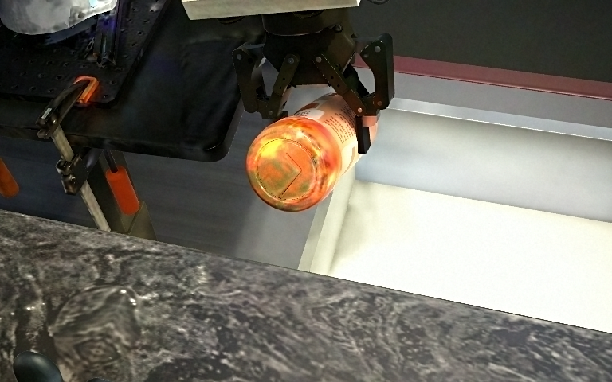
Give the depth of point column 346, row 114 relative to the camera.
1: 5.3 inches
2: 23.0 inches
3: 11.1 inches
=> 2
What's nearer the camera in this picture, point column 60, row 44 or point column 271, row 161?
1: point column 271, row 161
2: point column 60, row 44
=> 1
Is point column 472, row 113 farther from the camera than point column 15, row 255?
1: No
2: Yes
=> 2
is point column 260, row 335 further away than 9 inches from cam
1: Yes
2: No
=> 1
